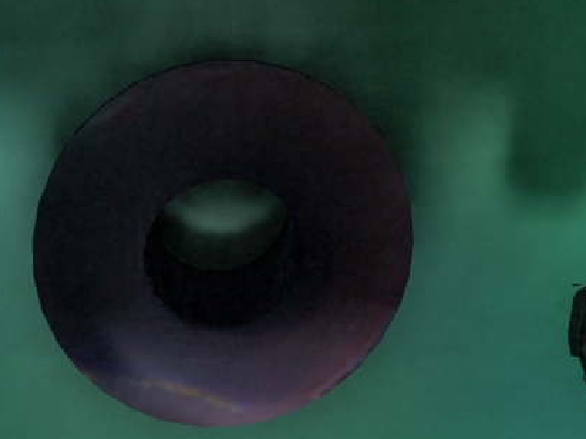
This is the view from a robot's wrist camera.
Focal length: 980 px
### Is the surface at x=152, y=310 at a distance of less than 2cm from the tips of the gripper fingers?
Yes

